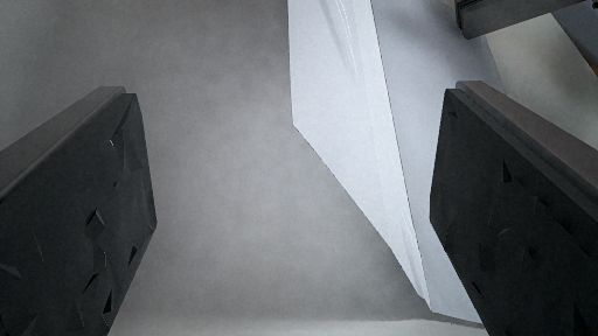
Given point [197, 303] and point [428, 272], return the one closer to the camera.
[a] point [428, 272] [b] point [197, 303]
-> b
Work out how far point [540, 43] is from the camera's viewpoint.
[a] 0.089 meters [b] 0.377 meters [c] 0.183 meters
-> b
Based on this photo, what's the distance between point [197, 303] and point [312, 286]?
[a] 0.035 meters [b] 0.193 meters [c] 0.110 meters [d] 0.062 meters
-> a
camera distance: point [312, 286] less than point [56, 277]?
[a] No [b] Yes
-> a
Could you estimate how far point [412, 91] is from the camera?
[a] 0.110 meters [b] 0.221 meters [c] 0.448 meters
-> b
Could you work out the distance between point [56, 277] and point [540, 43]?
[a] 0.824 meters [b] 1.659 meters [c] 0.203 meters [d] 0.409 meters
-> d
How far is point [412, 91] away from point [428, 272]?
[a] 0.160 meters [b] 0.093 meters [c] 0.054 meters
-> b
